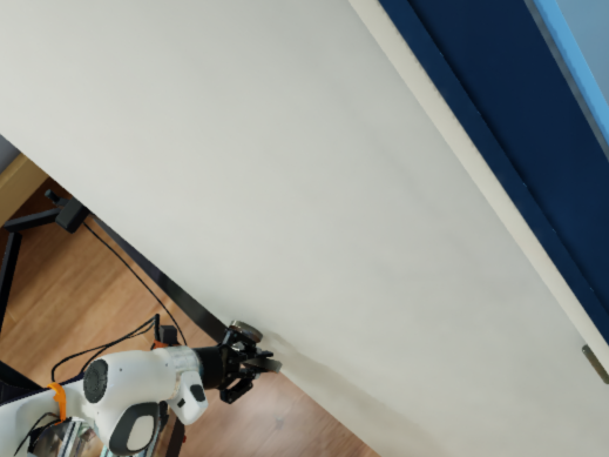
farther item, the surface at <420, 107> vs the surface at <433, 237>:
the surface at <433, 237>
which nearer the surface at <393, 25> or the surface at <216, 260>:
the surface at <393, 25>
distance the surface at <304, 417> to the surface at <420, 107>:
2.07 m
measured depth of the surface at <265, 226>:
1.37 m
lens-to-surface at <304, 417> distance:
2.90 m
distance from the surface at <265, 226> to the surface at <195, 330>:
2.03 m
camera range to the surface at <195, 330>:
3.35 m
